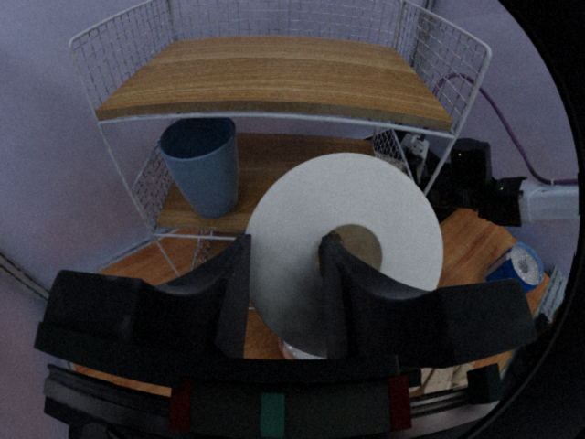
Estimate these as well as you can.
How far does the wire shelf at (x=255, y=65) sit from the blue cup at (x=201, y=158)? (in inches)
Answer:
3.8
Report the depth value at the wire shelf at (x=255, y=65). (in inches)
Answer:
8.7
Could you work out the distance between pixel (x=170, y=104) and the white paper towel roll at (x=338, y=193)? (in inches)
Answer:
5.5
